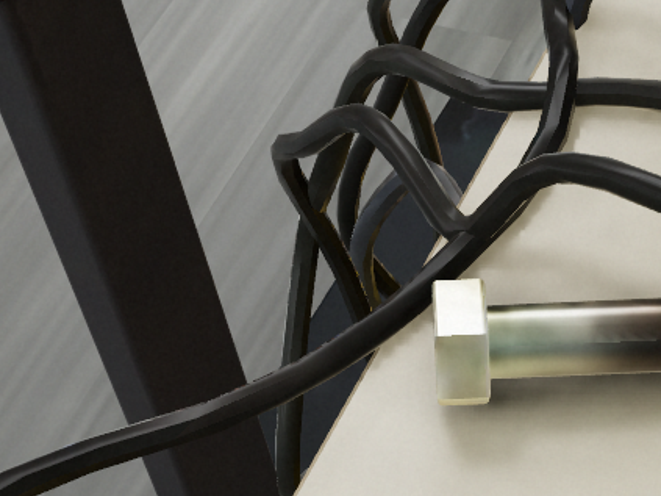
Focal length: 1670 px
the hex bolt seen at (561, 343) or the point at (149, 406) in front: the hex bolt seen at (561, 343)
the point at (232, 321) distance to camera: 146.0 centimeters
the point at (621, 102) farther than the point at (108, 456) by: 3.9 centimeters
closer one (the point at (602, 409), the point at (355, 282)): the point at (602, 409)
the point at (441, 273) z-depth: 24.3 centimeters
straight-line distance the hex bolt seen at (561, 343) to the point at (602, 409): 1.3 centimeters
